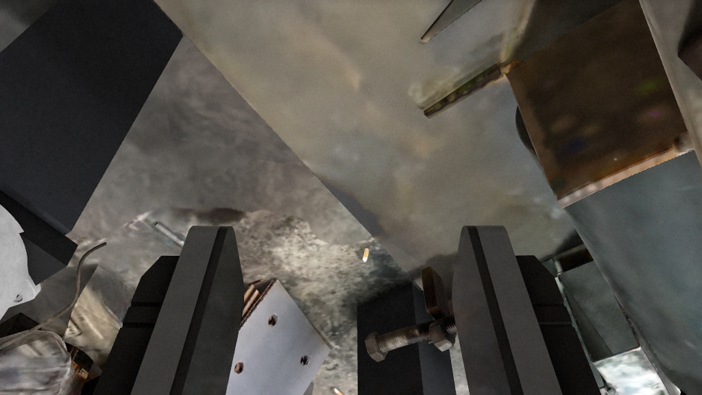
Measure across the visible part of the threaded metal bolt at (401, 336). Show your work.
Real size ≈ 6.3 cm
Edge pixels: (367, 350), (429, 325)
Size in the image = √((429 − 367)² + (350 − 325)²) = 67 px
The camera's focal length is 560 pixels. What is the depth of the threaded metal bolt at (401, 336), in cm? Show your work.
Distance from the camera = focal length × real size ÷ size in the image = 560 × 6.3 ÷ 67 = 52.7 cm
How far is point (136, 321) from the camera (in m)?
0.086
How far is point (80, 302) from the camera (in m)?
1.077
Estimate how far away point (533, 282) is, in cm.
9.2
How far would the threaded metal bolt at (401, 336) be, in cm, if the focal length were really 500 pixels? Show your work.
Distance from the camera = focal length × real size ÷ size in the image = 500 × 6.3 ÷ 67 = 47.0 cm
